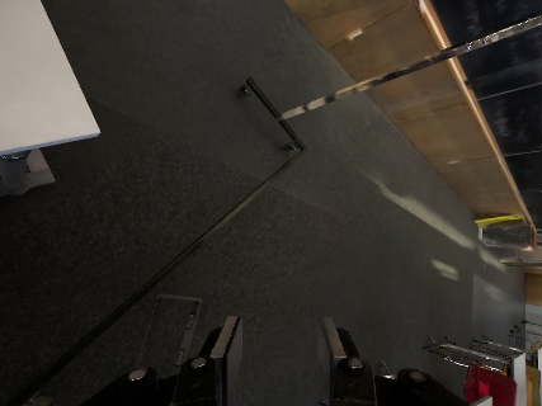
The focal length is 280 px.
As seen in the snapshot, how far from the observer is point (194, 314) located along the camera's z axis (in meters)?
1.234

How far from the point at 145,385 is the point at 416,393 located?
0.269ft

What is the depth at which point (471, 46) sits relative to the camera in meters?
0.775

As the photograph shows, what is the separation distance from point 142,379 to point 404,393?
0.267 feet

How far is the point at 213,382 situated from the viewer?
0.282 ft

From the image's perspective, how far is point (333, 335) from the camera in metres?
0.116

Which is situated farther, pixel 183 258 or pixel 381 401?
pixel 183 258

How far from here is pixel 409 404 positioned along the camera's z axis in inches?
3.20

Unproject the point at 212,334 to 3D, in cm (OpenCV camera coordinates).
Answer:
(-2.6, 6.0, 12.7)

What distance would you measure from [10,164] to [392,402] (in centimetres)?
57.1

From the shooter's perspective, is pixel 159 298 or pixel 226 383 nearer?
pixel 226 383

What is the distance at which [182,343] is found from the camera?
119.2cm

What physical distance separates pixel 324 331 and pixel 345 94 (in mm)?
1135

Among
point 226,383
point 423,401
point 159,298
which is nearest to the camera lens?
point 423,401

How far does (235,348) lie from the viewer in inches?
4.76

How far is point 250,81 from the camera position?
1.292 metres

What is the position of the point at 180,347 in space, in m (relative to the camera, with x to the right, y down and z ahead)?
(-0.378, 0.608, 1.188)
